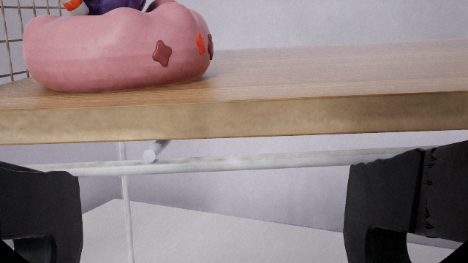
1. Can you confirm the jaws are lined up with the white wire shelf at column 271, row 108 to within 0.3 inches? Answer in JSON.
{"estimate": false}
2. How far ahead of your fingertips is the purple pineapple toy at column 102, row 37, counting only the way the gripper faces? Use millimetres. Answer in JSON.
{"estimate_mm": 59}
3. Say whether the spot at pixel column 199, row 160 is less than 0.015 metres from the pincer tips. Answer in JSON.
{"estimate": false}
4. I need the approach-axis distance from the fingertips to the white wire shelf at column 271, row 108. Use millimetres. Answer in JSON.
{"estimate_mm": 34}
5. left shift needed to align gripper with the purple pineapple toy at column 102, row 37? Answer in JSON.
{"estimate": true}
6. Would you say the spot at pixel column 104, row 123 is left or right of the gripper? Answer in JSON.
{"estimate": "left"}
